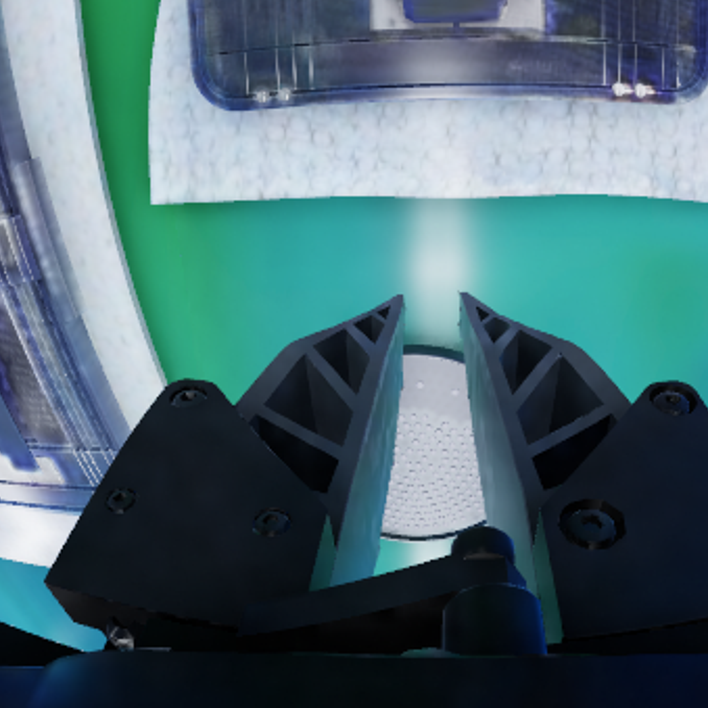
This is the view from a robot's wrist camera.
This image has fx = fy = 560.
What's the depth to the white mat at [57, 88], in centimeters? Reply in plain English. Looking through the camera, the white mat at [57, 88] is about 16.6 centimetres away.
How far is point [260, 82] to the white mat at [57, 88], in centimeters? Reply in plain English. Point [260, 82] and the white mat at [57, 88] sit about 8.3 centimetres from each other.
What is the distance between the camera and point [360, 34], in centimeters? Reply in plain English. The range from the camera to point [360, 34] is 14.0 centimetres.
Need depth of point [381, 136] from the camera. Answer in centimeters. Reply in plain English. Point [381, 136] sits 16.0 centimetres from the camera.
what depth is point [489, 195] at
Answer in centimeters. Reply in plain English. The range from the camera to point [489, 195] is 16.4 centimetres.
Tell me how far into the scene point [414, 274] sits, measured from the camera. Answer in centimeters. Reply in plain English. Point [414, 274] is at a depth of 18.7 centimetres.
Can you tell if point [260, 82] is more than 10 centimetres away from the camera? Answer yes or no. yes
